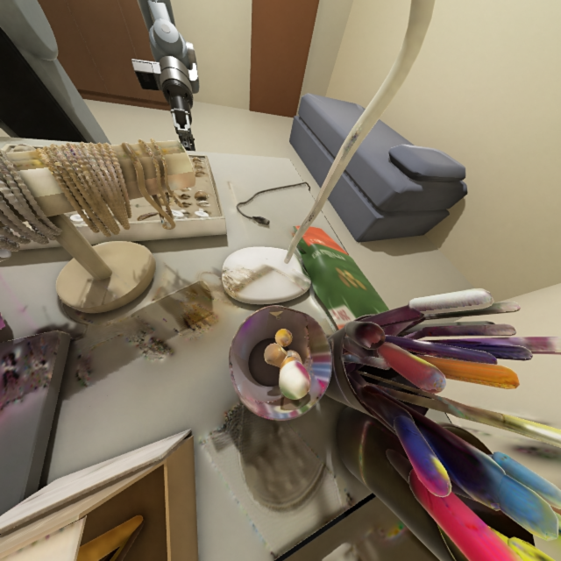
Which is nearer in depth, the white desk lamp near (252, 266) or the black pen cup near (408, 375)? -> black pen cup
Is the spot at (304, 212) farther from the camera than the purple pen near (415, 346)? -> yes
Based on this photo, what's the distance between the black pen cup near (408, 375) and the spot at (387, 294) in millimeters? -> 1402
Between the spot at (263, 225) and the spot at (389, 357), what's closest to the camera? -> spot at (389, 357)
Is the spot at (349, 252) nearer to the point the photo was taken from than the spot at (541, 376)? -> no
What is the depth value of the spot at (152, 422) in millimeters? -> 149
